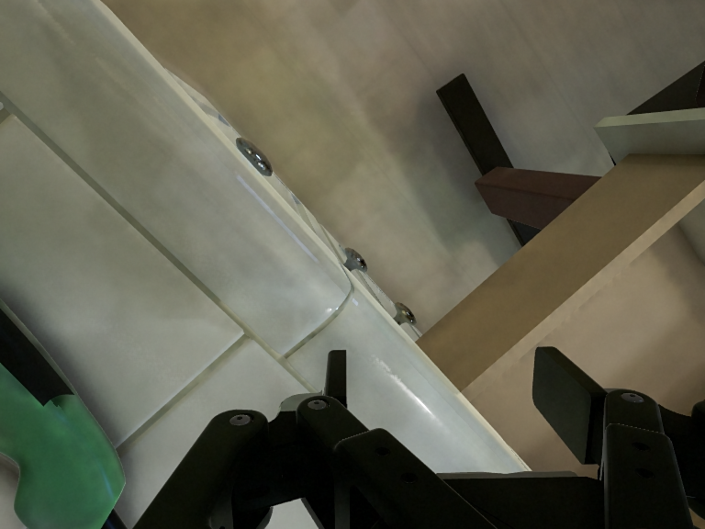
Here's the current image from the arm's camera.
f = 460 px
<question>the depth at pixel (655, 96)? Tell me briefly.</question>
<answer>I'd say 70.2 cm.</answer>
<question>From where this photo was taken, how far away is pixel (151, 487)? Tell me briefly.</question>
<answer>Close to 19.2 cm.</answer>
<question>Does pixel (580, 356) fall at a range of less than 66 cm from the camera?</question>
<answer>Yep</answer>
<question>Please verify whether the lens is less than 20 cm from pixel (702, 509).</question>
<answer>Yep</answer>
